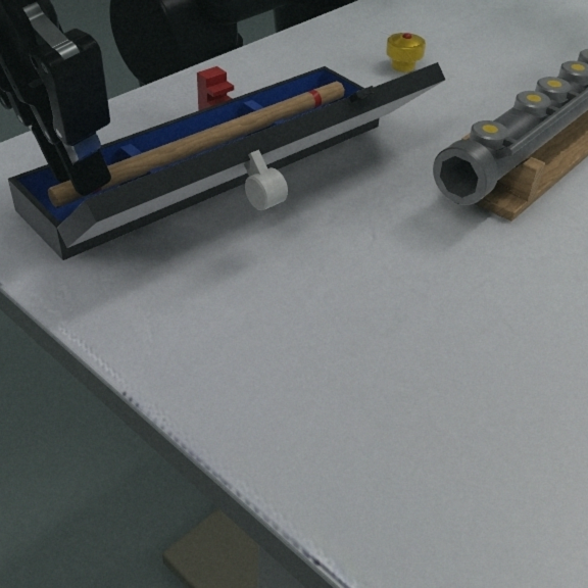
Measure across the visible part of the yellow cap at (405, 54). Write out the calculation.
Actual size ~ 3.1 cm
Edge pixels: (405, 32), (405, 72)
Apparent size = 72 - 32 = 40 px
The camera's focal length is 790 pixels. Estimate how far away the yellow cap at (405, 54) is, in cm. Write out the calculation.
Depth = focal length * actual size / apparent size = 790 * 3.1 / 40 = 61.2 cm
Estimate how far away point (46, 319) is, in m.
0.42
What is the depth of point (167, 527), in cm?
121.0
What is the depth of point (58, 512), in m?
1.22
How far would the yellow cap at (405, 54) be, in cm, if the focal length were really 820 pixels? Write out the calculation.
Depth = focal length * actual size / apparent size = 820 * 3.1 / 40 = 63.5 cm
